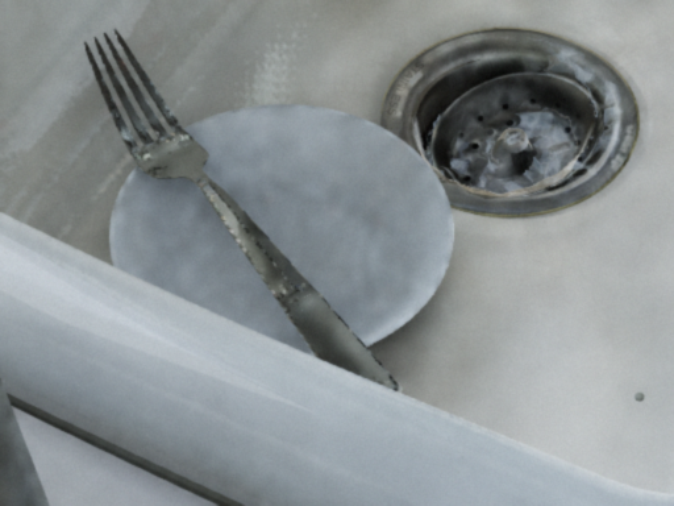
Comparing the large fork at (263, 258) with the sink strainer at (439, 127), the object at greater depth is the sink strainer.
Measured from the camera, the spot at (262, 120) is 76.0 centimetres away.
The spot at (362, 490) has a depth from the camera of 45.6 centimetres.
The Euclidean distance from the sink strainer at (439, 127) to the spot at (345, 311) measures 14.2 centimetres.
